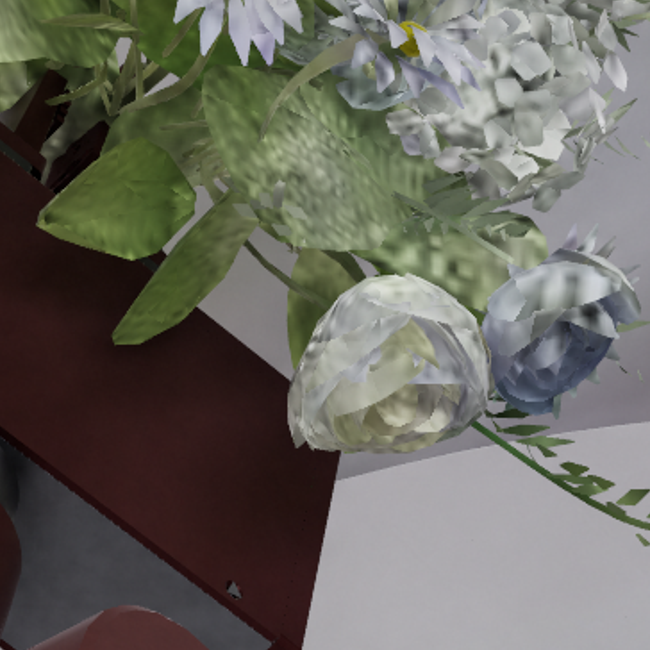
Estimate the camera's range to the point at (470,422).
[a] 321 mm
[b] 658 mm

[b] 658 mm

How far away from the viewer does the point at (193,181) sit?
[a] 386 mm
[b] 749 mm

[b] 749 mm

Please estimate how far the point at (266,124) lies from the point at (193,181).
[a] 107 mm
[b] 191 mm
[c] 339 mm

[a] 107 mm

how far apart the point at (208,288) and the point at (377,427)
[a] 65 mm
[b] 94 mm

[a] 65 mm

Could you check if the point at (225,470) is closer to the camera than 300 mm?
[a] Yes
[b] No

[b] No

